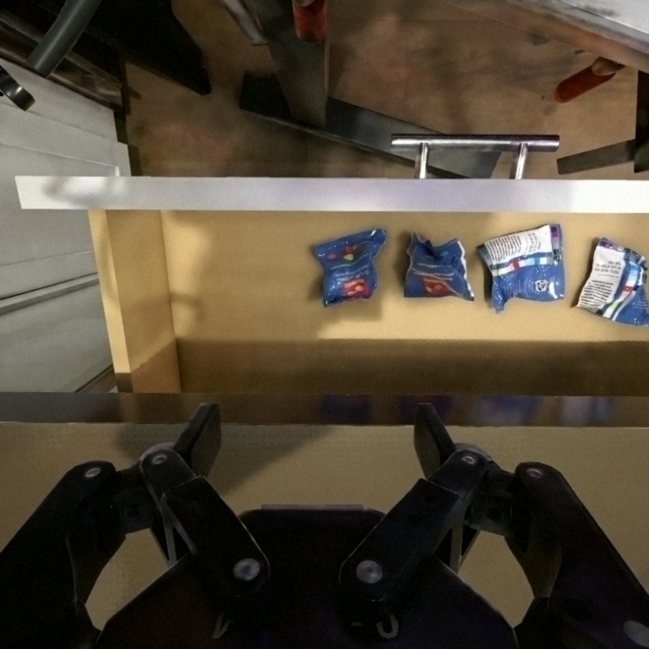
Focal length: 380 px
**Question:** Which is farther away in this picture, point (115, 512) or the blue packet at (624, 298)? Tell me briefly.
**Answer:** The blue packet at (624, 298) is the more distant one.

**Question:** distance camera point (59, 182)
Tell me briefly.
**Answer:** I'd estimate 22.6 cm.

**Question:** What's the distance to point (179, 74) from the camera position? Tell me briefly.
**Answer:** Close to 86.7 cm.

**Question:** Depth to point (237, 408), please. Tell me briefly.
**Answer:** Around 24.1 cm.

